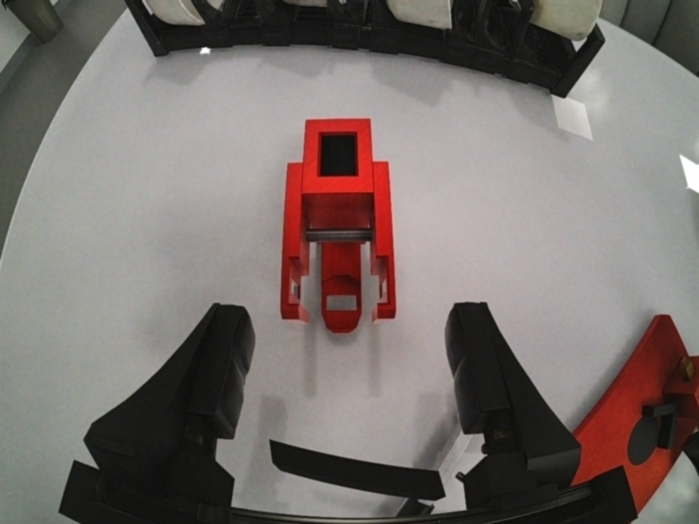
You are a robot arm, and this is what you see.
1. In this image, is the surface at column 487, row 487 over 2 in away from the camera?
yes
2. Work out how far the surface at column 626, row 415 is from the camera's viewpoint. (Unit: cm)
15.8 cm
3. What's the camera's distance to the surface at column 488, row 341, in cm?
10.3 cm
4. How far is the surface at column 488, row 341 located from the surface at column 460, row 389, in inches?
0.7 in
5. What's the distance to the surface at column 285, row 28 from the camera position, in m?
0.220 m
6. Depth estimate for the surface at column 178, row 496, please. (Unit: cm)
6.2 cm
